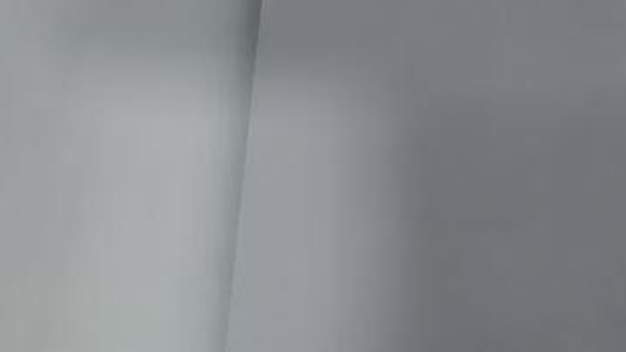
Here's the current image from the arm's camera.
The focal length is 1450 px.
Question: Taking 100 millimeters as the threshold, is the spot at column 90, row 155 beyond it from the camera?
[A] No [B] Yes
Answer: A

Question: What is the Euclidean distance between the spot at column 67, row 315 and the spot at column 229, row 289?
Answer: 10 millimeters

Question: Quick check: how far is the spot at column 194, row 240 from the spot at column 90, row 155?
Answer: 8 millimeters

